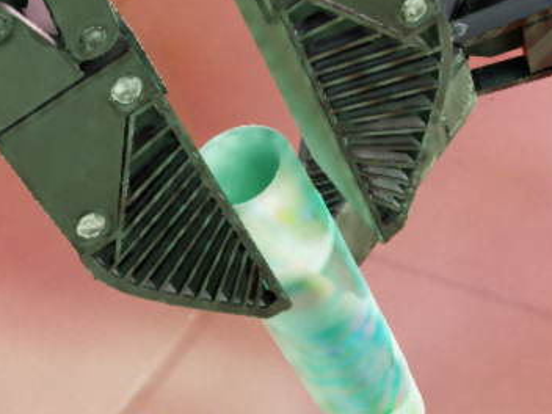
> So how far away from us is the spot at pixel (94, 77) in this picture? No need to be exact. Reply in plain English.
Maybe 0.18 m.
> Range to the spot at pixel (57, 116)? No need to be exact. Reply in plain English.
Close to 0.19 m.
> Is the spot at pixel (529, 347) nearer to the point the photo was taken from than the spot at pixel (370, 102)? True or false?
false
